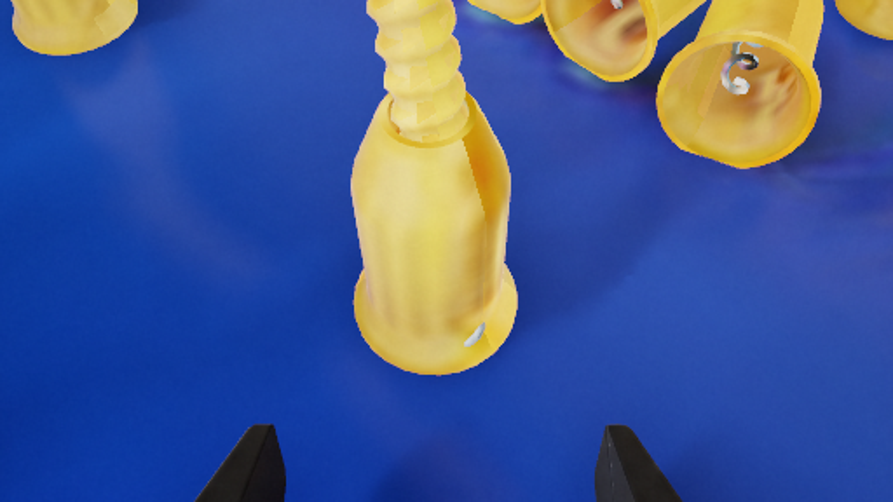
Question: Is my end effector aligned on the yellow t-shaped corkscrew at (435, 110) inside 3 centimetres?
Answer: no

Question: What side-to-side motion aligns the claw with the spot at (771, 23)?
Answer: right: 7.2 centimetres

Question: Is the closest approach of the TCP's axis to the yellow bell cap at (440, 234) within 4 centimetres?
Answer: yes

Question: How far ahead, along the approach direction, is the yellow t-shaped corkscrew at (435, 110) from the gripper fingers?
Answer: approximately 2.7 centimetres

